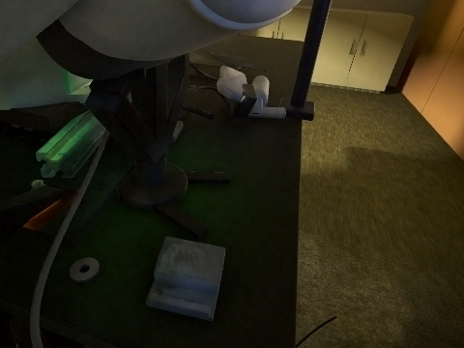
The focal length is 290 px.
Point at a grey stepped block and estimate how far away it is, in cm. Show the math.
Pixel: (193, 276)
Opposite edges: (178, 313), (195, 241)
Size in the image = sqrt((195 - 178)^2 + (313 - 241)^2) = 74 px
Real size ≈ 4.5 cm
Distance = focal length * real size / size in the image = 290 * 4.5 / 74 = 17.6 cm
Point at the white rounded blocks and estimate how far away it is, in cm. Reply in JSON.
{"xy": [229, 80], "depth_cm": 39.8}
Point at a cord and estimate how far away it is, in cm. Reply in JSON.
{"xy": [43, 279], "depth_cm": 17.1}
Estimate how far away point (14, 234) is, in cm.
22.2
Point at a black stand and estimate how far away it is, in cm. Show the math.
Pixel: (159, 109)
Opposite edges: (133, 69), (188, 233)
Size in the image = sqrt((188 - 133)^2 + (233 - 69)^2) = 173 px
Real size ≈ 12.8 cm
Distance = focal length * real size / size in the image = 290 * 12.8 / 173 = 21.5 cm
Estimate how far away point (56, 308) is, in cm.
17.5
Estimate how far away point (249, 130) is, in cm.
39.9
